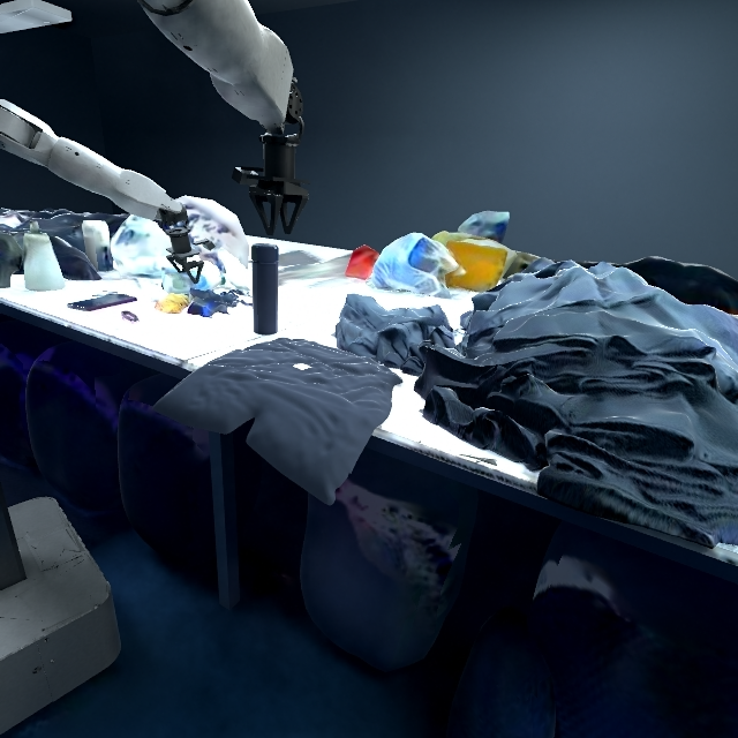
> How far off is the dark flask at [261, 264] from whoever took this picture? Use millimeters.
~1071 mm
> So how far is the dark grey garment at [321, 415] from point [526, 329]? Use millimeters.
~391 mm
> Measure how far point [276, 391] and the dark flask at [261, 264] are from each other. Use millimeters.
~416 mm
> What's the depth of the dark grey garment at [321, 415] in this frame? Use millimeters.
~727 mm
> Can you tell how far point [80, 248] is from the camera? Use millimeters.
~1860 mm
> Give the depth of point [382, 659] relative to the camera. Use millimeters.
~1013 mm
